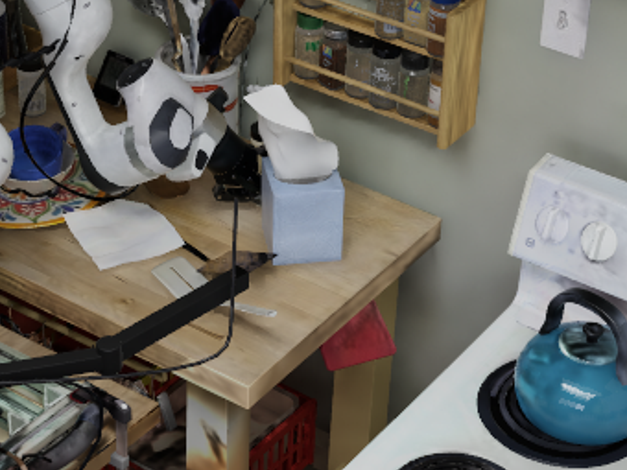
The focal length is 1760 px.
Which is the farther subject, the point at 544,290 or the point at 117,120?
the point at 117,120

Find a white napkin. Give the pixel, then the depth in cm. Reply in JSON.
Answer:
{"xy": [118, 244], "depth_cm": 278.4}

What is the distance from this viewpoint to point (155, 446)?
305.3 centimetres

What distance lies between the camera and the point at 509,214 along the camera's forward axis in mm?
2803

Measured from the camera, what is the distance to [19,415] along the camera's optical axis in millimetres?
2479

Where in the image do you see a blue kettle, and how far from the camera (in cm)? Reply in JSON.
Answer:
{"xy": [589, 391], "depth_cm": 237.2}

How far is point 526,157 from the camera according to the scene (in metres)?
2.73

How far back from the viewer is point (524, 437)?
7.985 ft

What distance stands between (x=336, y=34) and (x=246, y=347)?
1.712 feet

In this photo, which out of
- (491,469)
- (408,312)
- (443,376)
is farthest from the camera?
(408,312)

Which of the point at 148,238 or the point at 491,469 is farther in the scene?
the point at 148,238

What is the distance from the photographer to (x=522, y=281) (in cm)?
267.6

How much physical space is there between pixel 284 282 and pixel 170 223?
223 millimetres

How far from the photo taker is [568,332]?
2435mm

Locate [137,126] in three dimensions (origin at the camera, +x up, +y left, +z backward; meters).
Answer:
(0.163, 0.263, -2.638)

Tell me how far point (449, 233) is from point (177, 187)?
1.491 ft

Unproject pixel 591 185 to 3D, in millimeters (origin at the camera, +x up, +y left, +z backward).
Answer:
(72, -399, -2532)

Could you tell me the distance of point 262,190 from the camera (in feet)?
9.15

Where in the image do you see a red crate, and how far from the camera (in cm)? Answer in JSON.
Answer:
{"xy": [286, 465], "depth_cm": 317.8}

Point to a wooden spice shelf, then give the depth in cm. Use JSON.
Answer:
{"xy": [286, 6], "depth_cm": 275.7}

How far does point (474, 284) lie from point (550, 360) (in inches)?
20.50
